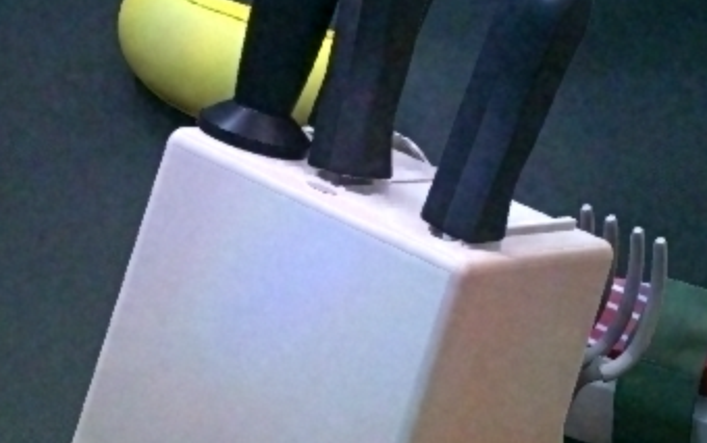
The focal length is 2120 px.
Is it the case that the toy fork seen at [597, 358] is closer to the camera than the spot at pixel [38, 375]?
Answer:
Yes
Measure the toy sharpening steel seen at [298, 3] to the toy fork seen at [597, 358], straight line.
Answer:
Roughly 10.1 centimetres
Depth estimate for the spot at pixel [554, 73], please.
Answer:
Roughly 38.2 centimetres
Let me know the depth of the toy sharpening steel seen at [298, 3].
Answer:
Roughly 40.3 centimetres
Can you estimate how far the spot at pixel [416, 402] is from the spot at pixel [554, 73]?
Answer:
Roughly 6.4 centimetres
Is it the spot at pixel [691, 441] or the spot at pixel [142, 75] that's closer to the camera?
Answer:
The spot at pixel [691, 441]
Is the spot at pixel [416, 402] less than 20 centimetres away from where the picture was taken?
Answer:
No
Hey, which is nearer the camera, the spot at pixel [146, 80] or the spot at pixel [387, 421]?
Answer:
The spot at pixel [387, 421]
